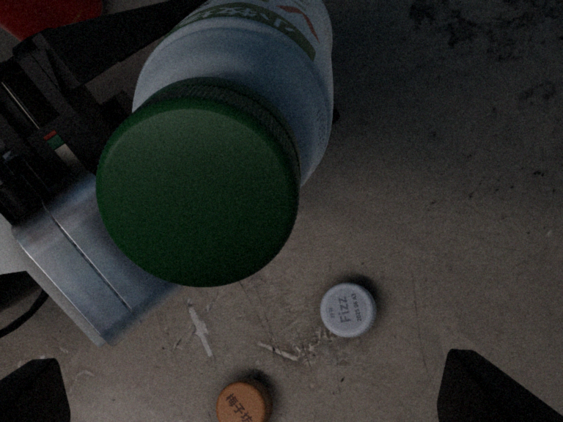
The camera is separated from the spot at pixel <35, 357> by 37 cm.
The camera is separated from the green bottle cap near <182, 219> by 11 cm.
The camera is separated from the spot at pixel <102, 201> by 11 cm.
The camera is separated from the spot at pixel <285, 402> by 33 cm.
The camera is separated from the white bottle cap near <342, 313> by 32 cm.
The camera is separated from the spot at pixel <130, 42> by 19 cm.
